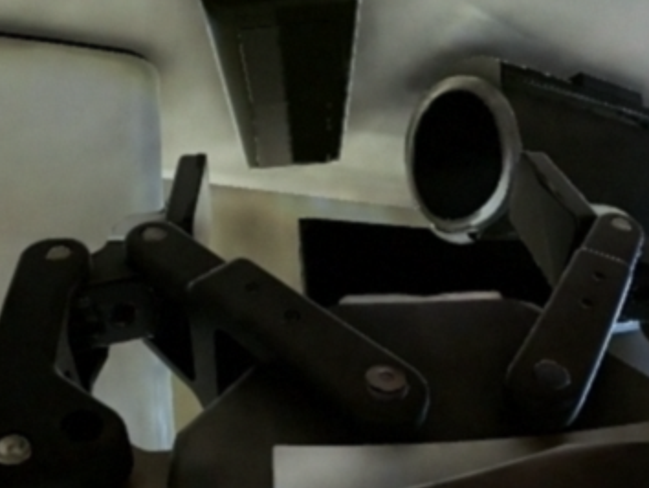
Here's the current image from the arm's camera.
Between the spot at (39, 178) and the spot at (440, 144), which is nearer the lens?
spot at (39, 178)
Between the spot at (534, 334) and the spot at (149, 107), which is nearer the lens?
spot at (534, 334)
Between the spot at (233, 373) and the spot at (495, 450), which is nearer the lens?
spot at (495, 450)
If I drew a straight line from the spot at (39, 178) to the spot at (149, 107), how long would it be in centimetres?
5.5
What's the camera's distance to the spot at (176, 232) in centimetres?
11.4
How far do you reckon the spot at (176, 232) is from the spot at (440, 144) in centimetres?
16.6
